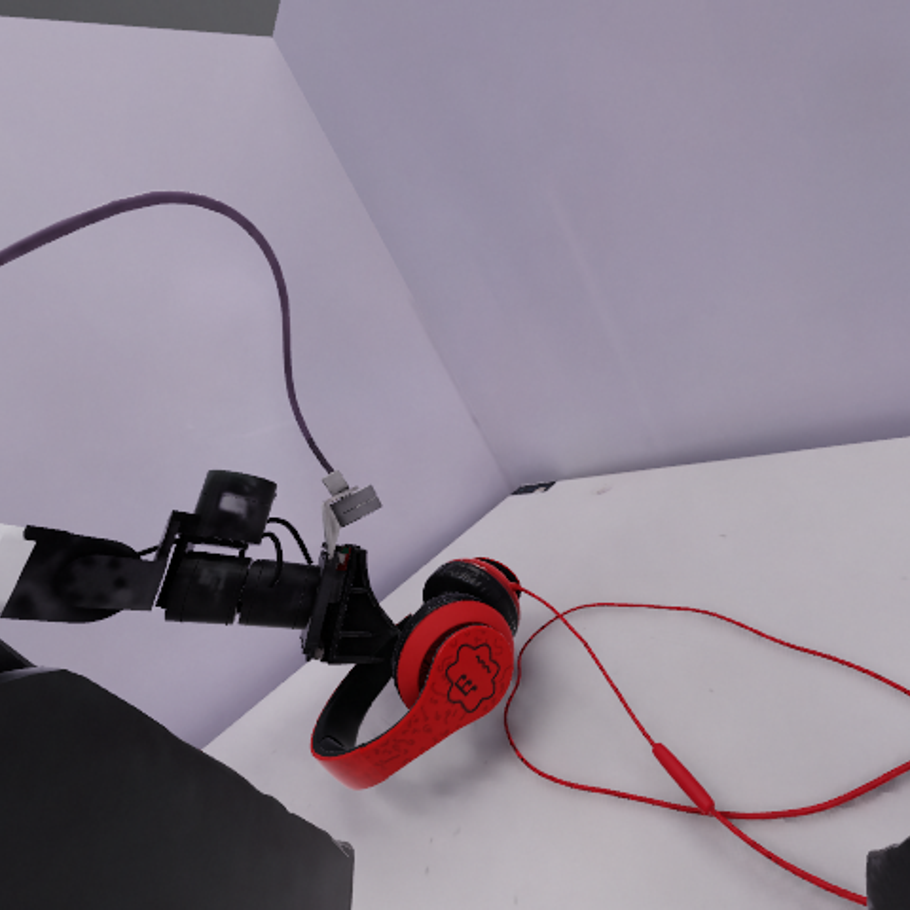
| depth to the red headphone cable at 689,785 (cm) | 22 |
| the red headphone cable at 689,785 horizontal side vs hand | right |
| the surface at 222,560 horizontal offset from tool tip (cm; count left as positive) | 26 |
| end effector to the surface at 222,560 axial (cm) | 31 |
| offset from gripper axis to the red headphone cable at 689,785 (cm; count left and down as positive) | [-7, 9] |
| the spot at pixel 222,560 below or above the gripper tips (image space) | above |
